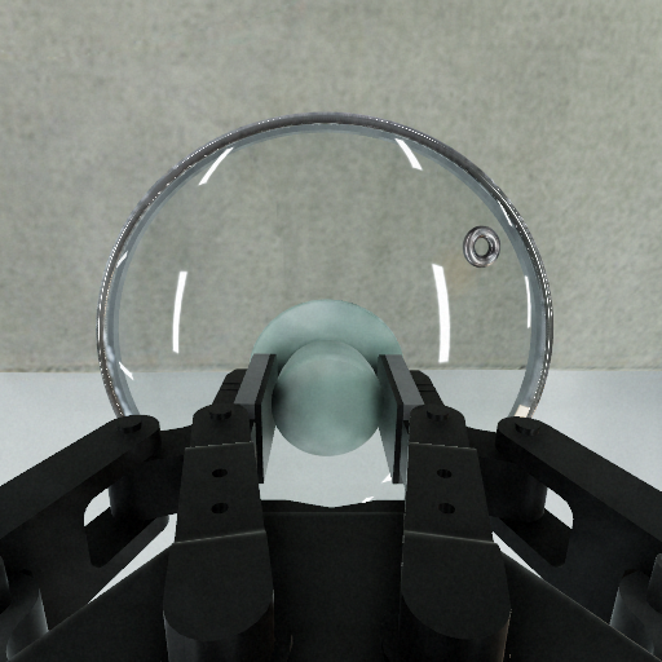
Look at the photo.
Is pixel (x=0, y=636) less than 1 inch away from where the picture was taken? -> No.
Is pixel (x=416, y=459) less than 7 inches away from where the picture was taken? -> Yes.
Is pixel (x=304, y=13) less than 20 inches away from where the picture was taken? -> Yes.
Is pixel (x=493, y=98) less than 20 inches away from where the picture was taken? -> Yes.
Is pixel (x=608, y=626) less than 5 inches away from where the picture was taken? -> Yes.
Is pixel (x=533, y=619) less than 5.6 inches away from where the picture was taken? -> Yes.
